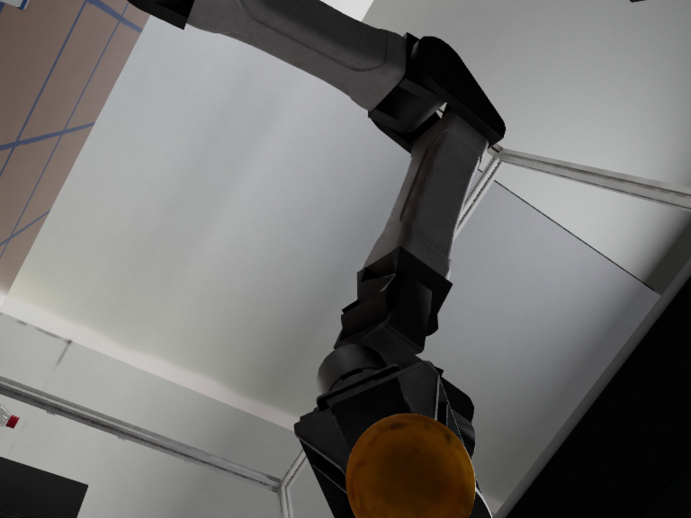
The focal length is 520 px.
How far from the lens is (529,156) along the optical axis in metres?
1.29

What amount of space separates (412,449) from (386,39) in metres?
0.44

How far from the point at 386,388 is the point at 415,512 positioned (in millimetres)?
131

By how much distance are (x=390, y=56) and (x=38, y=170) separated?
781 millimetres

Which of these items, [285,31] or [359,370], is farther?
[285,31]

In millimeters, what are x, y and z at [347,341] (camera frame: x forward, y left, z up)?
(424, -2, -67)

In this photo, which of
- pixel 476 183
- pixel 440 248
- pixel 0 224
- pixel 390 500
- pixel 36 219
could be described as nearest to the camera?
pixel 390 500

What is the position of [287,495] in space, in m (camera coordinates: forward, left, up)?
(1.592, 0.176, -0.717)

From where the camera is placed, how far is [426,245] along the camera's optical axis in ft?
1.43

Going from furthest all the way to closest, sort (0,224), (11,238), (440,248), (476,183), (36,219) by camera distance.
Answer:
(476,183) > (36,219) > (11,238) > (0,224) > (440,248)

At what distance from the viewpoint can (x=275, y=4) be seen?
45.3 cm

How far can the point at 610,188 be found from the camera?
40.56 inches

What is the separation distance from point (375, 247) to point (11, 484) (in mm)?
1377

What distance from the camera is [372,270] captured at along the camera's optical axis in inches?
17.99

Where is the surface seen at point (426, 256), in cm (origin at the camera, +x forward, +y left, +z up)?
(42.7, -6.5, 0.2)

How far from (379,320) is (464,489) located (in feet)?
0.82

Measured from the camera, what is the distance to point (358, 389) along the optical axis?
0.28 metres

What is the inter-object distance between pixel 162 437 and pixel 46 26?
3.843ft

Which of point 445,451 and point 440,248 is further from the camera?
point 440,248

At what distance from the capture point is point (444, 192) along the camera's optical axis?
480mm

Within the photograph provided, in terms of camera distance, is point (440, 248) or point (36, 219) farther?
point (36, 219)

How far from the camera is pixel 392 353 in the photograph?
0.41 m

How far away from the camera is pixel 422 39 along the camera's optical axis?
0.51 meters
